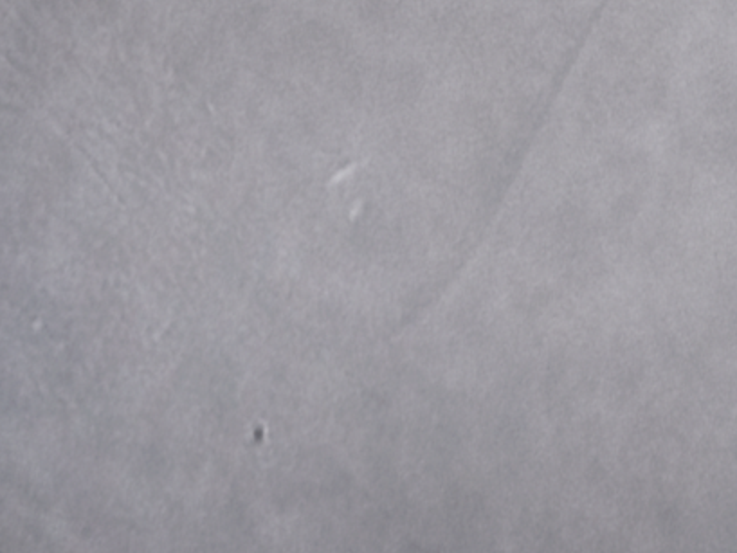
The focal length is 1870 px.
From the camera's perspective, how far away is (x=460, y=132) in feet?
2.327

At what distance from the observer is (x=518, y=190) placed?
0.709m

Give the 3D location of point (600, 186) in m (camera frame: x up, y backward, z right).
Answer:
(0.035, -0.719, 0.090)

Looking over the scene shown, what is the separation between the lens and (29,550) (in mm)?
627

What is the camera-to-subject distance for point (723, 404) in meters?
0.709

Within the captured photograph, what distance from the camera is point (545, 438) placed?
68.6 cm

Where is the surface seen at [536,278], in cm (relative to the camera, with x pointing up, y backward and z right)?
(-0.1, -70.2, 6.3)

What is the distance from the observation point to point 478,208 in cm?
70.3

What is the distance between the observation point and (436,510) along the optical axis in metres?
0.668

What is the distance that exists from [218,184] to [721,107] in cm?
20.7

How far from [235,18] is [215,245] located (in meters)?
0.088

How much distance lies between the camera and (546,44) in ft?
2.391

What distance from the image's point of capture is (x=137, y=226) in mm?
666

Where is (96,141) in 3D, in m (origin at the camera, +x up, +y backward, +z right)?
(0.048, -0.670, -0.097)
